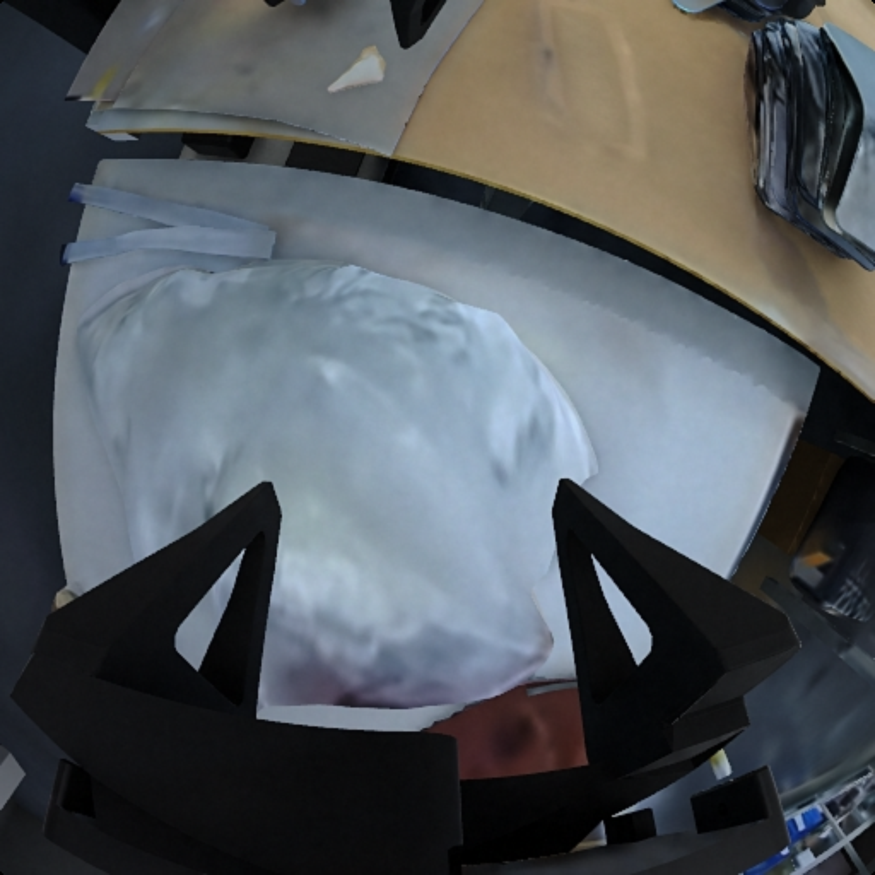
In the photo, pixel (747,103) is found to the right of the gripper.
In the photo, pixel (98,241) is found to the left of the gripper.
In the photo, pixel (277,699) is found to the left of the gripper.
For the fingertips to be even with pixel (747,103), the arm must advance twenty-two centimetres.
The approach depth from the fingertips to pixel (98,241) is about twenty-three centimetres.
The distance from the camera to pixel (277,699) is twenty-five centimetres.
